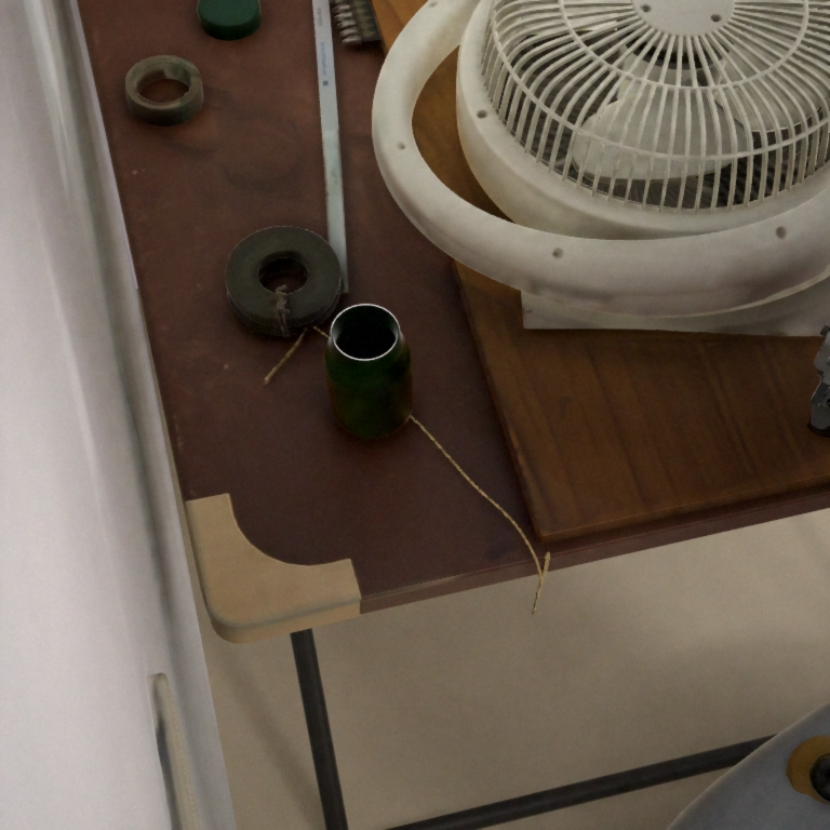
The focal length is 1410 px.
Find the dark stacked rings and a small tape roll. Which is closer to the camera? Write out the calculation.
Dark stacked rings: at (311, 309), depth ≈ 82.0 cm
Small tape roll: at (193, 102), depth ≈ 90.6 cm
Comparison: 82.0 < 90.6
Closer to the camera: dark stacked rings
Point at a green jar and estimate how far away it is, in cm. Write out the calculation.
Location: (364, 332)
Edges: (325, 374), (411, 368)
Size in the image = √((411 − 325)² + (374 − 368)²) = 86 px
True size ≈ 4.6 cm
Distance = focal length × true size ÷ size in the image = 1410 × 4.6 ÷ 86 = 75.4 cm
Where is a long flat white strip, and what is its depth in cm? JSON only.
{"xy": [333, 212], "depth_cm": 87.7}
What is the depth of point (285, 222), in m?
0.875
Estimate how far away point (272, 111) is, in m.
0.921
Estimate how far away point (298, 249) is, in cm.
84.3
